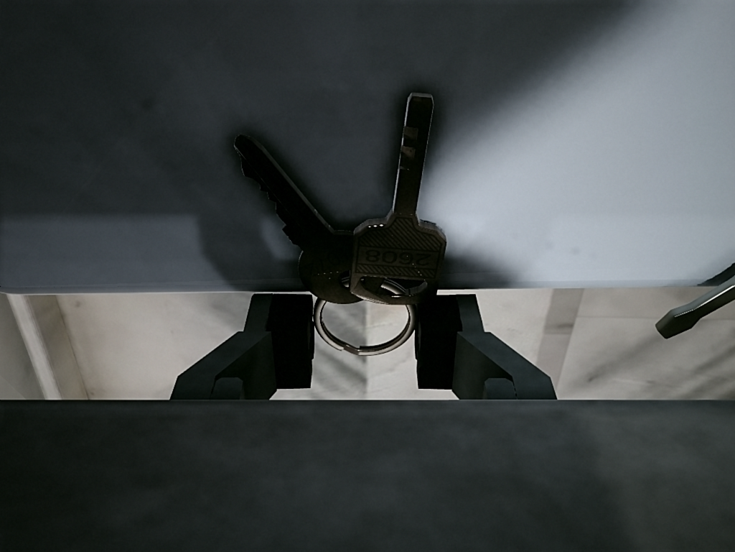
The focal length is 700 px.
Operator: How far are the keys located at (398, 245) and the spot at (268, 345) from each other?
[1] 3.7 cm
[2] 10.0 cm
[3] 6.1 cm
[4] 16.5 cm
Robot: [1]
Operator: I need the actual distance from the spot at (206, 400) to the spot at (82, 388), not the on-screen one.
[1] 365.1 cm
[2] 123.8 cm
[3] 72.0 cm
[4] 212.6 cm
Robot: [2]
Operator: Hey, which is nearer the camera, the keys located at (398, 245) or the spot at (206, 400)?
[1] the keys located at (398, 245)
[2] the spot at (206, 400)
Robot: [2]
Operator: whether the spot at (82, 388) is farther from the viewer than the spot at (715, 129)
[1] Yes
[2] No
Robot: [1]
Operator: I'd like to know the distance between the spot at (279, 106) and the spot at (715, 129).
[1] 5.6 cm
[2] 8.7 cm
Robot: [2]
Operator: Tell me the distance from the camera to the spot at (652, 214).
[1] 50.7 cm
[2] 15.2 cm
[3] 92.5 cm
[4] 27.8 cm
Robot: [2]
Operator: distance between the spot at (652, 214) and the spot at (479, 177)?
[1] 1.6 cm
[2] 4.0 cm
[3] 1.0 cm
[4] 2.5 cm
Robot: [2]
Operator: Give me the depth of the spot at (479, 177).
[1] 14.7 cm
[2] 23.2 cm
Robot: [1]
